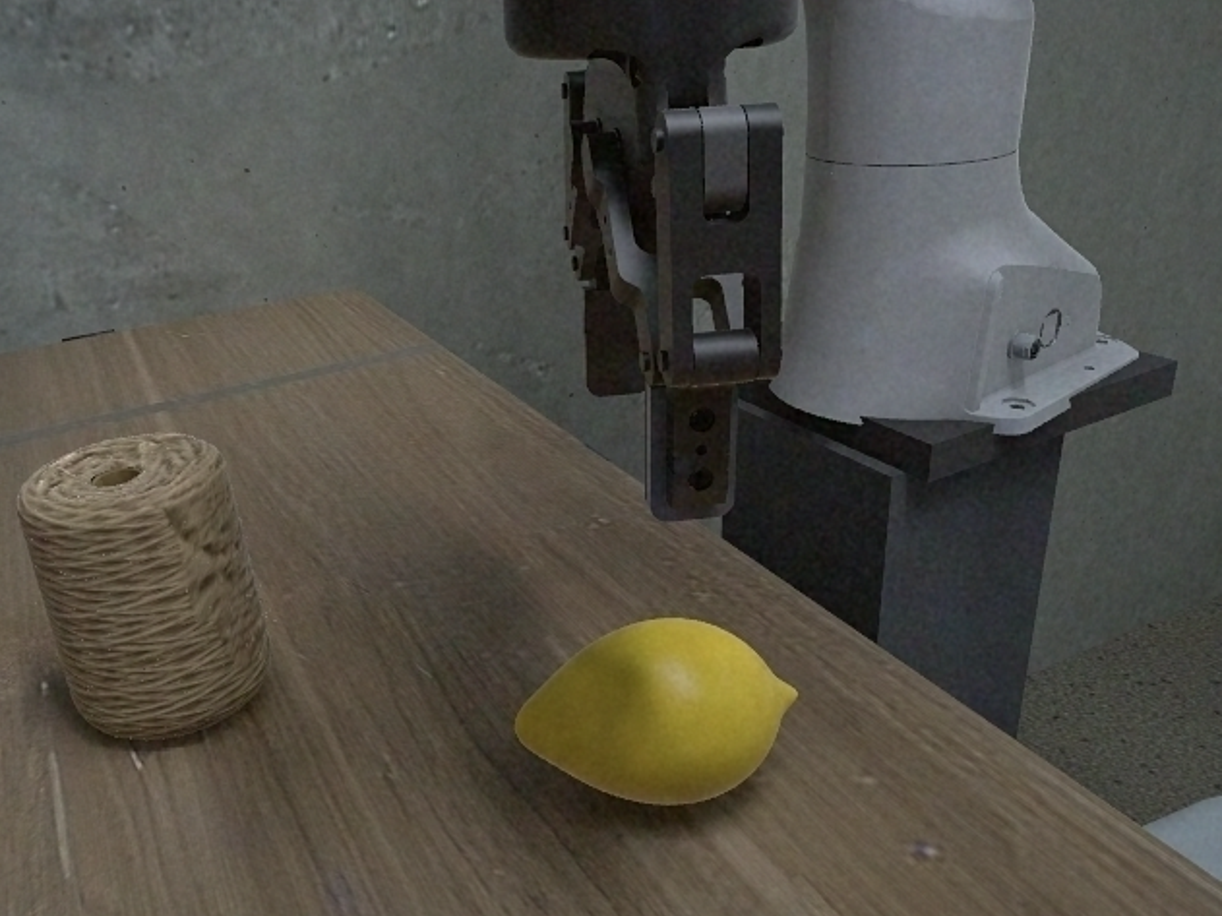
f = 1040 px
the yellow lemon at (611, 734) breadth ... 6.8 centimetres
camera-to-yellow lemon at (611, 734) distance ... 32.0 centimetres
